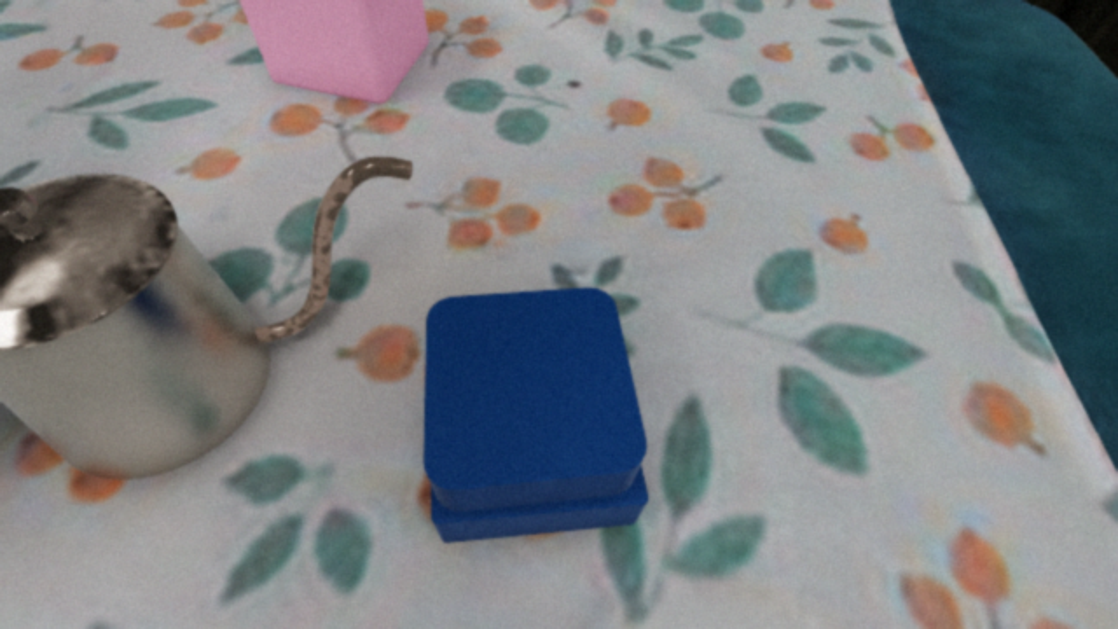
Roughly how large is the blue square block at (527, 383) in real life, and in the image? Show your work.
Real size ≈ 7.8 cm
Edge pixels: (519, 291), (542, 532)
Apparent size = √((542 − 519)² + (532 − 291)²) = 242 px
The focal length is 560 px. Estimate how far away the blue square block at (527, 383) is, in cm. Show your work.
Distance from the camera = focal length × real size / apparent size = 560 × 7.8 / 242 = 18.0 cm
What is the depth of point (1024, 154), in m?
0.323
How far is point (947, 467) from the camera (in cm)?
20.6
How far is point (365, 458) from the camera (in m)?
0.198
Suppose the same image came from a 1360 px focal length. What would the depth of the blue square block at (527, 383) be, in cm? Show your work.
Distance from the camera = focal length × real size / apparent size = 1360 × 7.8 / 242 = 43.8 cm
